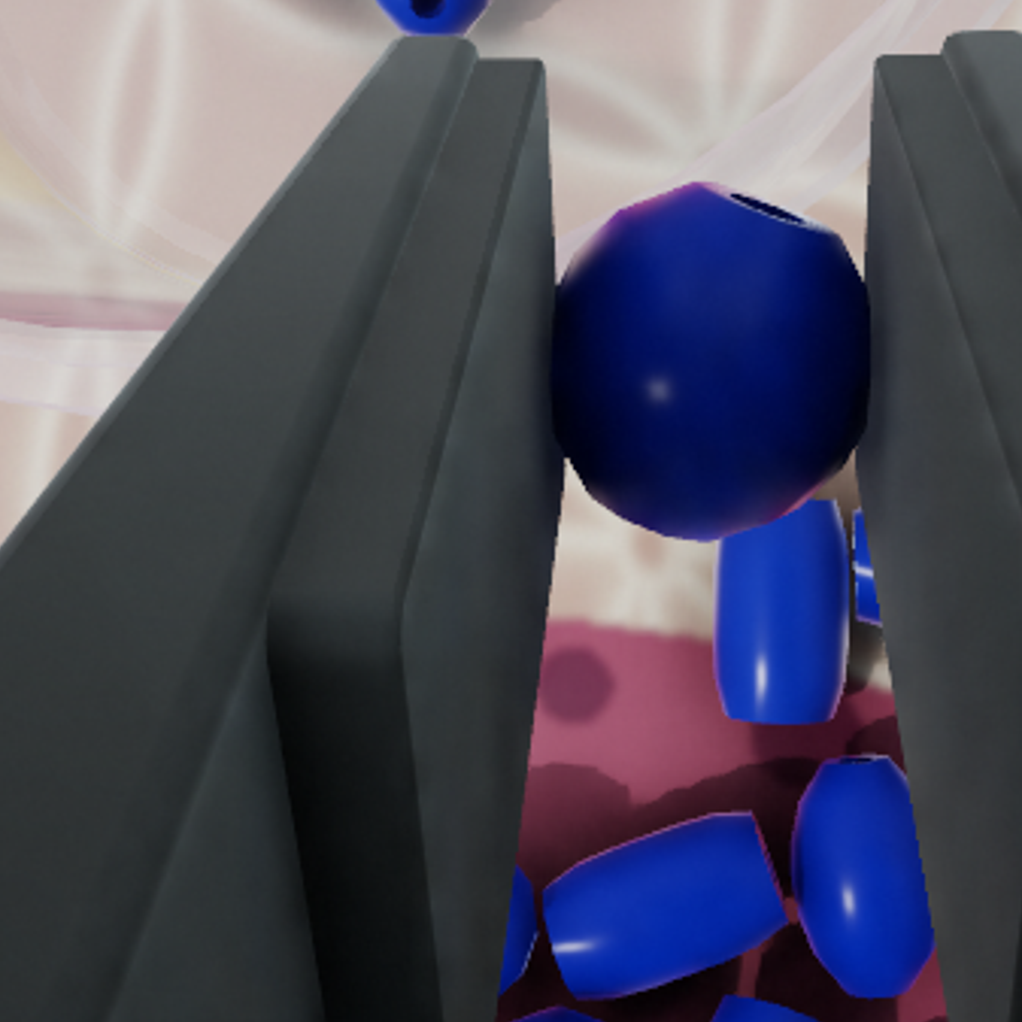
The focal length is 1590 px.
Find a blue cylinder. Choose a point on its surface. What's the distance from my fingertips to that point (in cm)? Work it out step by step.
Where the fingertips would meet: at (709, 273), depth ≈ 7.7 cm
Blue cylinder: at (786, 644), depth ≈ 16.7 cm
Ahead = object depth − fingertip depth = 16.7 − 7.7 = 9.0 cm
Right of the fingertips ≈ 1.0 cm
Down from the fingertips ≈ 3.7 cm
Total distance = √(ahead² + right² + down²) = √(9.0² + 1.0² + 3.7²) = 9.8 cm
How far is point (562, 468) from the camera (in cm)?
7.9
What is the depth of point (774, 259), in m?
0.070
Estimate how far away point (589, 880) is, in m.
0.166
